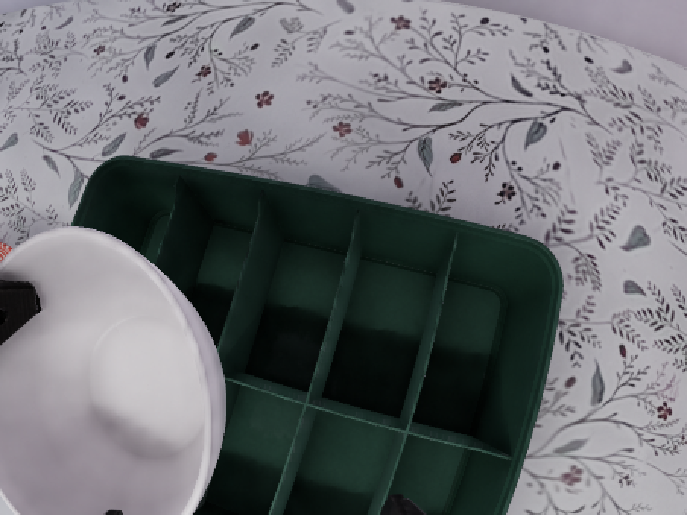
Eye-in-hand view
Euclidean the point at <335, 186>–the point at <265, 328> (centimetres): 12
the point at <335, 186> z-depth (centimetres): 35
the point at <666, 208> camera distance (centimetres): 33
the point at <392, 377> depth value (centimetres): 31
